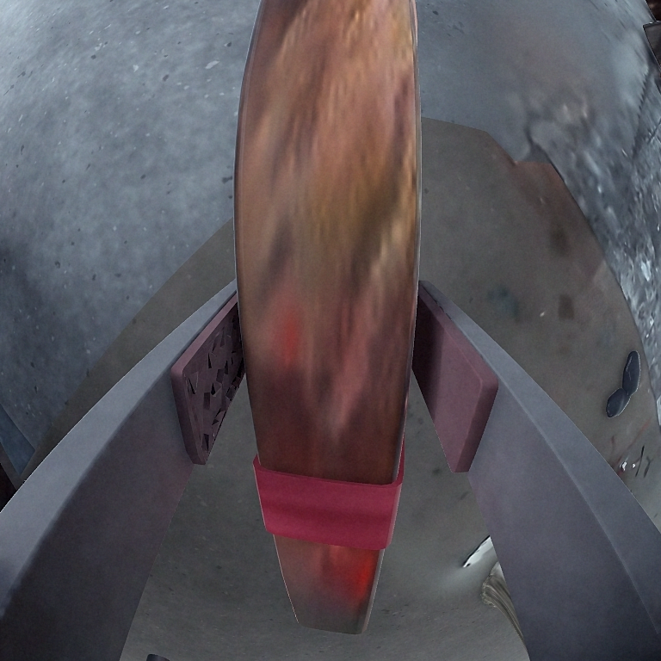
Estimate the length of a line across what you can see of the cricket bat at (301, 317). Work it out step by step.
Physical size ≈ 3.3 cm
Edge pixels: (239, 317), (415, 317)
Size in pixels = 415 − 239 = 176 px
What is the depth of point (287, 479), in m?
0.062
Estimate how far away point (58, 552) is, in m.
0.017
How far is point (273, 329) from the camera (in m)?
0.061
